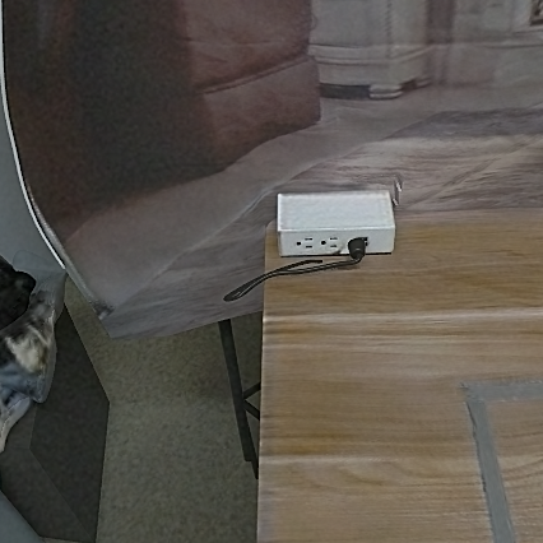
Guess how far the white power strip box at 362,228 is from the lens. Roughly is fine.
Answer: 0.80 m
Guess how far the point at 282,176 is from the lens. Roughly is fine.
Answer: 0.85 m
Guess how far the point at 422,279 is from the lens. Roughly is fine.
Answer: 0.80 m
